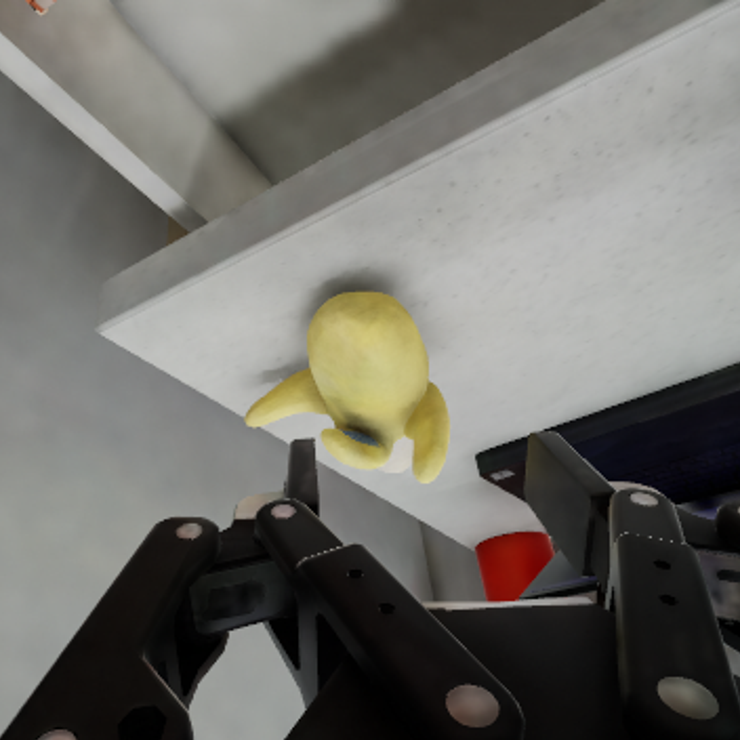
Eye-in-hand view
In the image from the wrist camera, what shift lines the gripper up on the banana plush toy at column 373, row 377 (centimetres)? left by 0.5 centimetres / up by 0.1 centimetres
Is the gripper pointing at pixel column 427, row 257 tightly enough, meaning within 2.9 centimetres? no
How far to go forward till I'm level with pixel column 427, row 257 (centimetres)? 10.3 centimetres
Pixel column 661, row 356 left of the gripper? no
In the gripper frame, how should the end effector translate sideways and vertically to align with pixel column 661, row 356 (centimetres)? right by 17.6 centimetres / down by 1.8 centimetres
